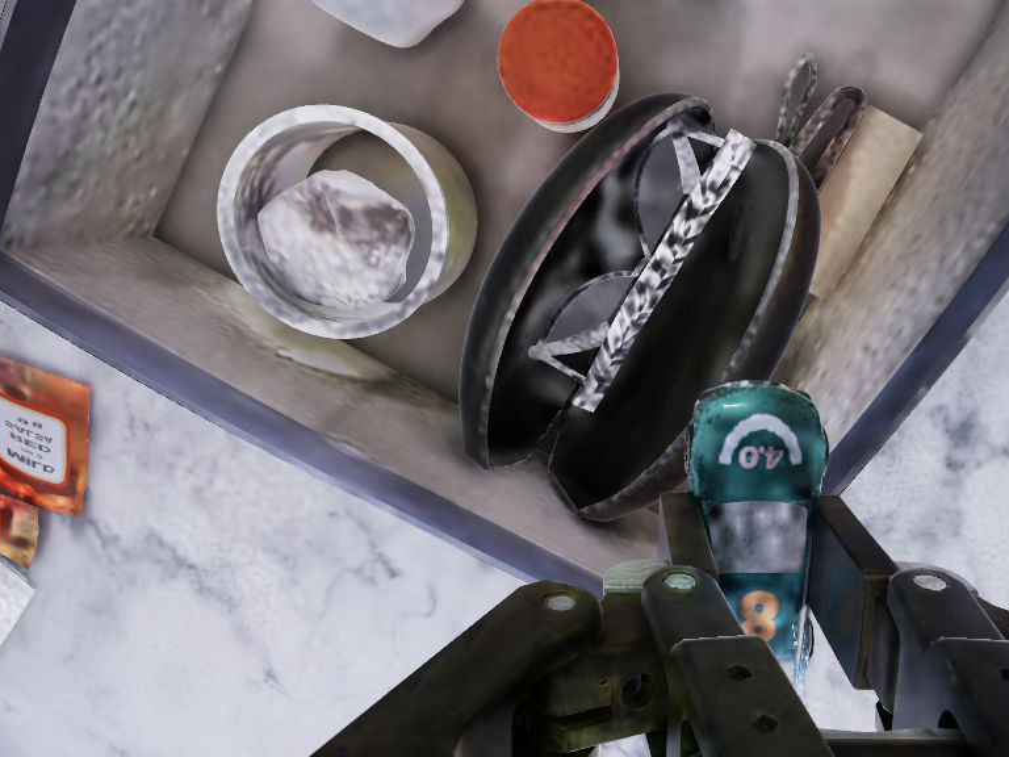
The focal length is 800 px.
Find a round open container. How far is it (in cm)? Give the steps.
Location: (359, 249)
Opposite edges: (219, 185), (467, 264)
Size in pixels = √((467 - 219)² + (264 - 185)²) = 260 px
True size ≈ 9.5 cm
Distance from the camera = focal length × true size / size in pixels = 800 × 9.5 / 260 = 29.2 cm
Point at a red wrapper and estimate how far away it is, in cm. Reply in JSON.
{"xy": [41, 427], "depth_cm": 36.6}
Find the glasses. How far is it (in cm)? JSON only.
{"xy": [673, 166], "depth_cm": 31.4}
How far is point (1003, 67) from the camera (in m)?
0.294
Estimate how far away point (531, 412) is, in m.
0.347
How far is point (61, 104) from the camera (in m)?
0.259
